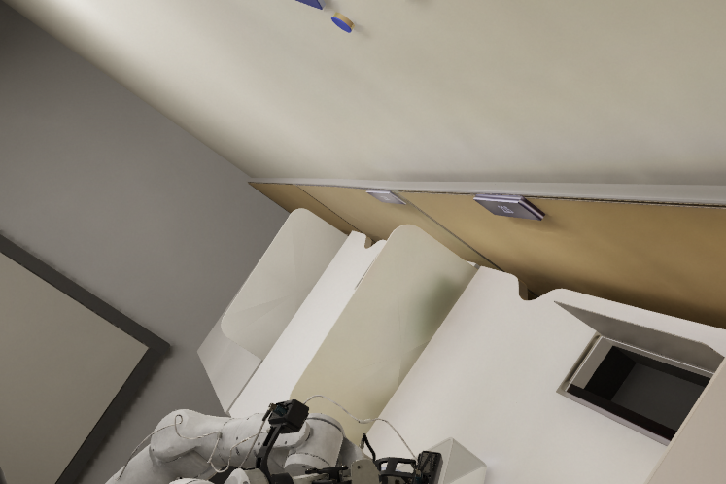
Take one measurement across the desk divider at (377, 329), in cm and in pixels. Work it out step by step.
Physical size ≈ 21.5 cm
Edges: (344, 307), (418, 356)
Size in pixels = √((418 - 344)² + (356 - 307)²) = 89 px
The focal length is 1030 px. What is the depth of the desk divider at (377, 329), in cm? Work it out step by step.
Depth = focal length × physical size / size in pixels = 1030 × 21.5 / 89 = 248.8 cm
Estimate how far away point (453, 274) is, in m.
2.430
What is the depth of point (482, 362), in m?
2.100
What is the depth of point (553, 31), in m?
1.073
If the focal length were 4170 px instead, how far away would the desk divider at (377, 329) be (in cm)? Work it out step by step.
Depth = focal length × physical size / size in pixels = 4170 × 21.5 / 89 = 1007.4 cm
